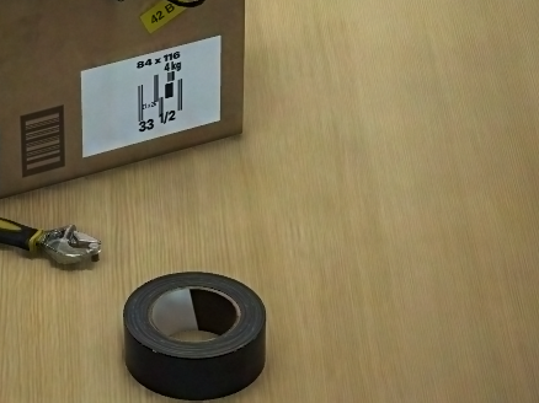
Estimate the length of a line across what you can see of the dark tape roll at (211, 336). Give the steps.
Real size ≈ 12.4 cm
Edges: (124, 336), (265, 336)
Apparent size = 265 - 124 = 141 px
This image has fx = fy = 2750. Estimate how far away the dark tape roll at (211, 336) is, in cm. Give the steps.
Depth = focal length * real size / apparent size = 2750 * 12.4 / 141 = 241.8 cm
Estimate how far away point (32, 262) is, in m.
2.594
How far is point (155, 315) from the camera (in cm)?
246.5
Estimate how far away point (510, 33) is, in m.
2.933
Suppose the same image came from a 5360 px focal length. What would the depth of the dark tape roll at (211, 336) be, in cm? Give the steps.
Depth = focal length * real size / apparent size = 5360 * 12.4 / 141 = 471.4 cm
